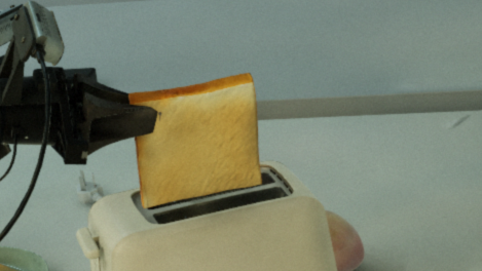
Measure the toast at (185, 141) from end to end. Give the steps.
Real span: about 11.4 cm
Opposite edges: (135, 151), (257, 129)
Span in pixels = sqrt((257 - 135)^2 + (151 - 129)^2) = 124 px
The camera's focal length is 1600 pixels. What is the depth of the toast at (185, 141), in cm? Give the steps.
Distance from the camera = focal length * real span / span in pixels = 1600 * 11.4 / 124 = 147.1 cm
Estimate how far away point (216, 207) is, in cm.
156.6
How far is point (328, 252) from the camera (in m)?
1.54
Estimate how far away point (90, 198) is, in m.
2.01
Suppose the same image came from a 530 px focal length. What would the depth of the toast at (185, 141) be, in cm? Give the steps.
Distance from the camera = focal length * real span / span in pixels = 530 * 11.4 / 124 = 48.7 cm
